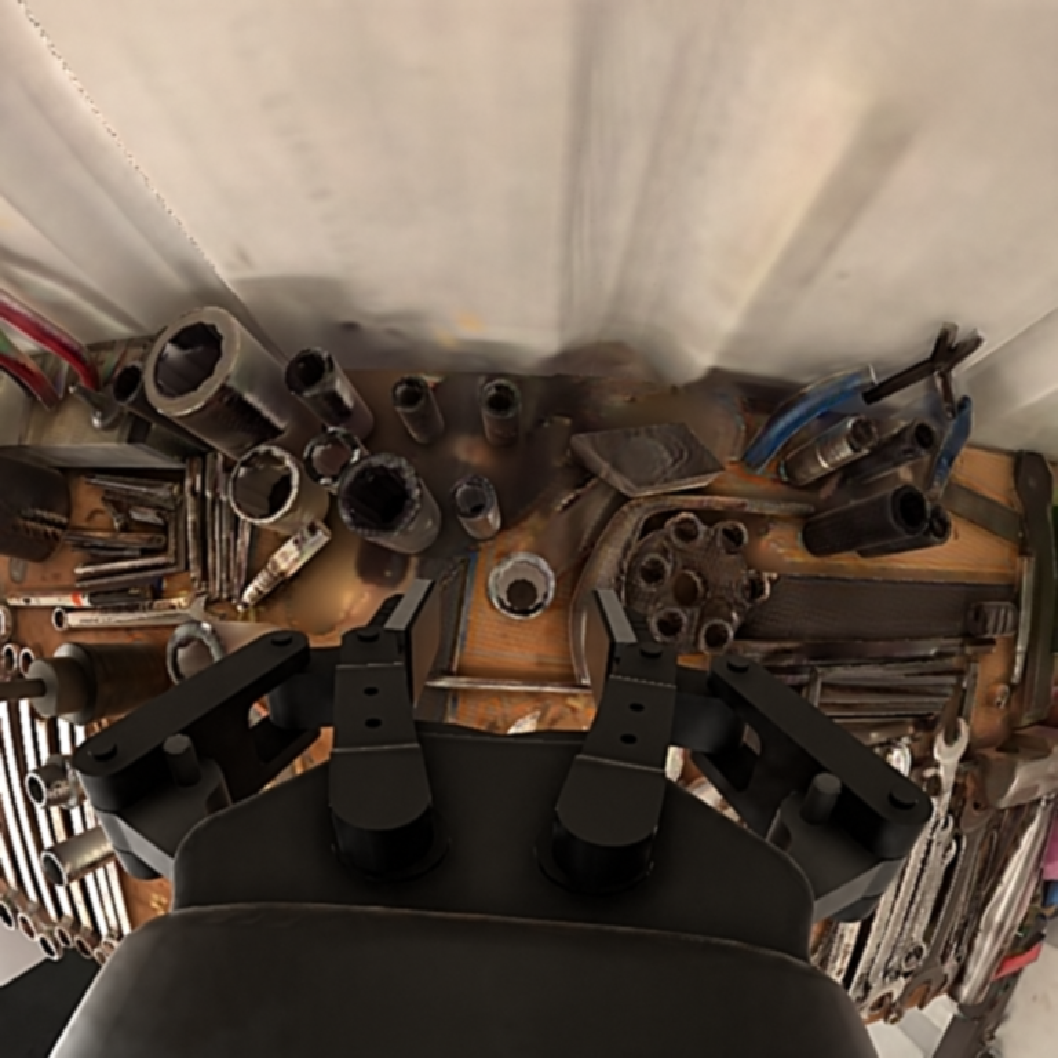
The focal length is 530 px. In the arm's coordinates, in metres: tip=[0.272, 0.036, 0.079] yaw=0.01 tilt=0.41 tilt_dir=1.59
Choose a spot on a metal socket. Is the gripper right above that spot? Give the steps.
Metal socket: pixel (524, 579)
Going straight down, the gripper lands at: (515, 618)
Error right in the picture ≈ 0.003 m
Error up in the picture ≈ 0.016 m
Picture right, in the arm's axes = (cos(yaw), sin(yaw)) = (cos(0.01), sin(0.01)) = (1.000, 0.010)
Picture up, in the arm's axes = (-sin(yaw), cos(yaw)) = (-0.010, 1.000)
Move = error right × picture right + error up × picture up = 0.003 × (1.000, 0.010) + 0.016 × (-0.010, 1.000) = (0.003, 0.016) m
Goal = tip + move = (0.272, 0.036) + (0.003, 0.016) = (0.275, 0.052) m
Distance to move = √(0.003² + 0.016²) = 0.016 m
Lined up (within 0.02 m)? 0.016 < 0.02, so yes
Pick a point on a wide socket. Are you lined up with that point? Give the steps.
Wide socket: pixel (259, 486)
Going straight down, the gripper lands at: (515, 618)
Error right in the picture ≈ -0.121 m
Error up in the picture ≈ 0.050 m
Picture right, in the arm's axes = (cos(yaw), sin(yaw)) = (cos(0.01), sin(0.01)) = (1.000, 0.010)
Picture up, in the arm's axes = (-sin(yaw), cos(yaw)) = (-0.010, 1.000)
Move = error right × picture right + error up × picture up = -0.121 × (1.000, 0.010) + 0.050 × (-0.010, 1.000) = (-0.121, 0.049) m
Goal = tip + move = (0.272, 0.036) + (-0.121, 0.049) = (0.151, 0.085) m
Distance to move = √((-0.121)² + 0.049²) = 0.131 m
Lined up (within 0.02 m)? 0.131 ≥ 0.02, so no
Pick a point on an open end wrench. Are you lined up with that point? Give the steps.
Open end wrench: pixel (951, 756)
Going straight down, the gripper lands at: (515, 618)
Error right in the picture ≈ 0.242 m
Error up in the picture ≈ -0.076 m
Picture right, in the arm's axes = (cos(yaw), sin(yaw)) = (cos(0.01), sin(0.01)) = (1.000, 0.010)
Picture up, in the arm's axes = (-sin(yaw), cos(yaw)) = (-0.010, 1.000)
Move = error right × picture right + error up × picture up = 0.242 × (1.000, 0.010) + (-0.076) × (-0.010, 1.000) = (0.243, -0.074) m
Goal = tip + move = (0.272, 0.036) + (0.243, -0.074) = (0.515, -0.038) m
Distance to move = √(0.243² + (-0.074)²) = 0.254 m
Lined up (within 0.02 m)? 0.254 ≥ 0.02, so no
